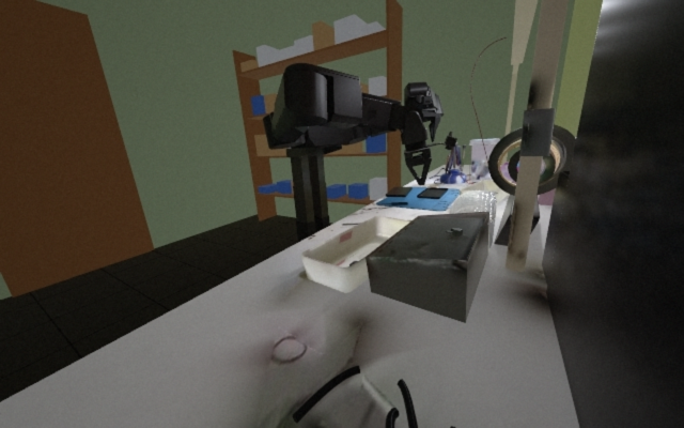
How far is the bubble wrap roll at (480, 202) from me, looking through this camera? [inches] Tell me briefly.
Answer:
Somewhere near 19.8 inches.
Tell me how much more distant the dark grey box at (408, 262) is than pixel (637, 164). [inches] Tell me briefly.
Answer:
6.1 inches behind.
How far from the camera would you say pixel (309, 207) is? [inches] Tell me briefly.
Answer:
About 44.6 inches.
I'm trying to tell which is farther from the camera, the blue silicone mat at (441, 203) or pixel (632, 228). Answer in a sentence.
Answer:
That's the blue silicone mat at (441, 203).
